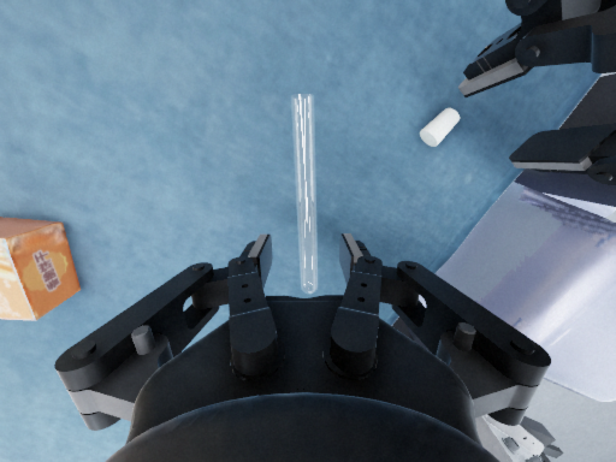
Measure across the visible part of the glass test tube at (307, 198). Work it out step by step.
Physical size ≈ 19.0 cm
Edges: (302, 94), (312, 293)
Size in the image = √((312 - 302)² + (293 - 94)²) = 199 px
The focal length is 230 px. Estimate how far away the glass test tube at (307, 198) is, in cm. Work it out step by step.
Depth = focal length × physical size / size in the image = 230 × 19.0 / 199 = 22.0 cm
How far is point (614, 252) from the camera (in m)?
0.236
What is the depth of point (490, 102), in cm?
20.2
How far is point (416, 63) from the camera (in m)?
0.191
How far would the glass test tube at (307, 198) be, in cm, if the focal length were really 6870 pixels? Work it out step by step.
Depth = focal length × physical size / size in the image = 6870 × 19.0 / 199 = 655.9 cm
